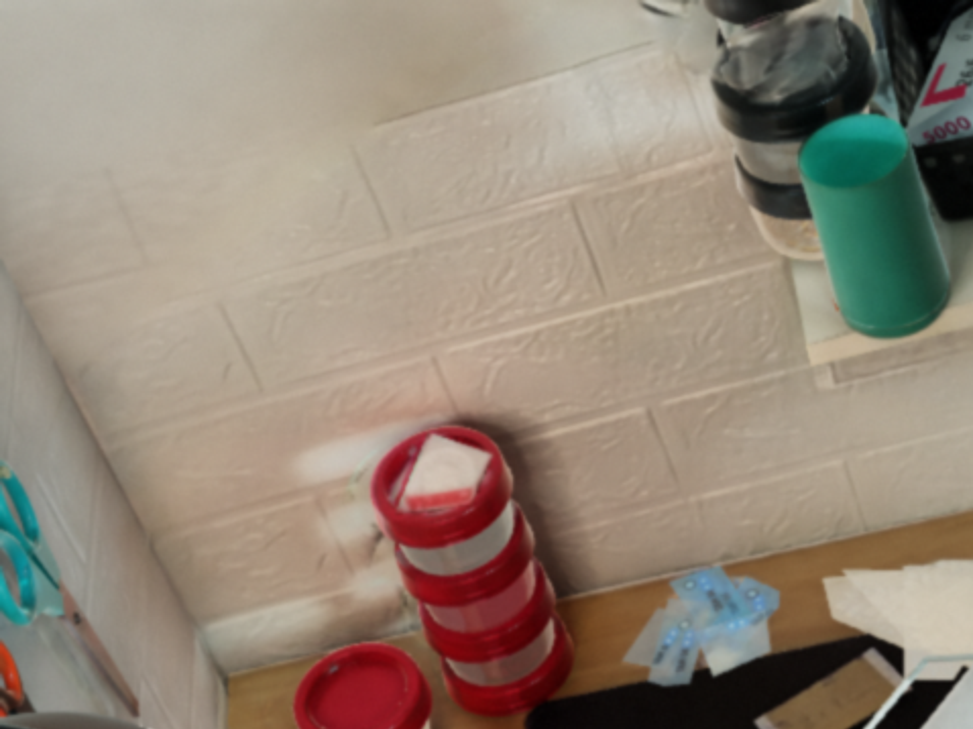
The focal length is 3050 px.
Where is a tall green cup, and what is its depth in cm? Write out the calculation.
Location: (866, 192)
Opposite edges: (842, 116), (902, 325)
Apparent span = sqrt((902 - 842)^2 + (325 - 116)^2) = 217 px
True span: about 10.1 cm
Depth = focal length * true span / apparent span = 3050 * 10.1 / 217 = 142.0 cm
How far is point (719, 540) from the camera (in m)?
1.786
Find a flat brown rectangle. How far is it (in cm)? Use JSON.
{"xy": [843, 689], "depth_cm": 170.2}
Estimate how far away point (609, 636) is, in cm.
177.6
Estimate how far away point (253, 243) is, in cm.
160.3
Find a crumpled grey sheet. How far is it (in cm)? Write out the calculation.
Location: (770, 47)
Opposite edges: (727, 61), (840, 45)
Apparent span = sqrt((840 - 727)^2 + (61 - 45)^2) = 114 px
True span: about 5.2 cm
Depth = focal length * true span / apparent span = 3050 * 5.2 / 114 = 139.1 cm
